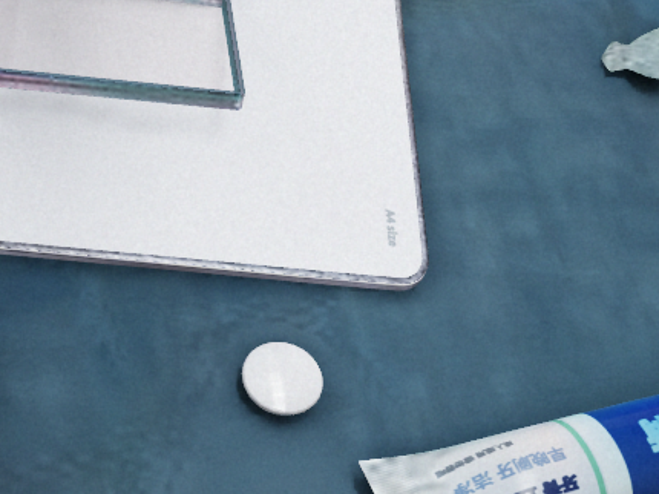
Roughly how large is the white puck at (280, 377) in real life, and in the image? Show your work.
Physical size: about 3.0 cm
Opposite edges: (253, 350), (311, 408)
Apparent size = sqrt((311 - 253)^2 + (408 - 350)^2) = 82 px
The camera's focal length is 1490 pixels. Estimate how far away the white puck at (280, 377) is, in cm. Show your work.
Distance from the camera = focal length * physical size / apparent size = 1490 * 3.0 / 82 = 54.5 cm
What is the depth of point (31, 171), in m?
0.57
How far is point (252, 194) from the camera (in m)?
0.58
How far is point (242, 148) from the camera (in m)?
0.59
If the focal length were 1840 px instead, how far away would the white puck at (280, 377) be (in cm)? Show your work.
Distance from the camera = focal length * physical size / apparent size = 1840 * 3.0 / 82 = 67.3 cm
